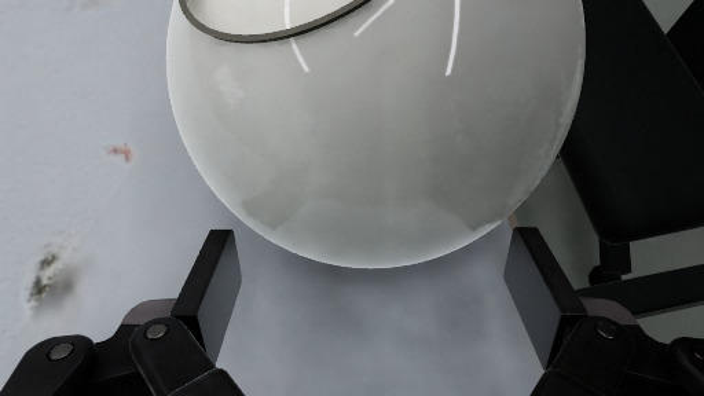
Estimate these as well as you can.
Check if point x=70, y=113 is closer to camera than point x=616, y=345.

Nope.

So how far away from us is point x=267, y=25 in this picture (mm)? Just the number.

112

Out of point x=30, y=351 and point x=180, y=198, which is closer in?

point x=30, y=351

